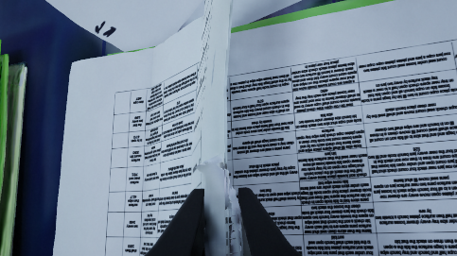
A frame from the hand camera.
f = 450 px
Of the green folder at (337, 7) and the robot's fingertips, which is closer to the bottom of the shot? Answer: The robot's fingertips are closer to the bottom edge than the green folder at (337, 7).
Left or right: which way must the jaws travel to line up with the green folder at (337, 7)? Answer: I'm going with right.
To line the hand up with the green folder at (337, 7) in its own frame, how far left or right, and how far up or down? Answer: Move the gripper 3.2 inches to the right and 0.5 inches down.
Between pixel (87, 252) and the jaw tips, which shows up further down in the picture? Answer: Pixel (87, 252) is further down in the picture.
